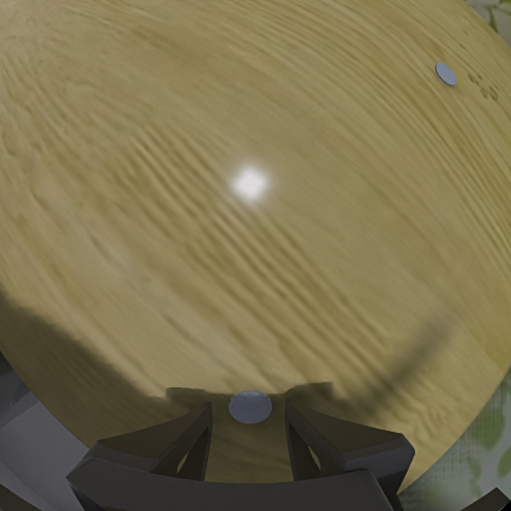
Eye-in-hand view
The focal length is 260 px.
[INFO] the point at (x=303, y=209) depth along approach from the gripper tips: 0.5 centimetres.
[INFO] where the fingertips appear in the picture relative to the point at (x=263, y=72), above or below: Below.
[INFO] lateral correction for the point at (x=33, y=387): Left by 15.2 centimetres.
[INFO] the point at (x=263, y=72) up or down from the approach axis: Up.
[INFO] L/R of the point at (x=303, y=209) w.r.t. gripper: Right.
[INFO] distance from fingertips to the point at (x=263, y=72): 17.7 centimetres.
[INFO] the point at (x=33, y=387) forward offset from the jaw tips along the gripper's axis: 0.7 centimetres.
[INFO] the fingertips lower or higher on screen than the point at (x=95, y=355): Lower.
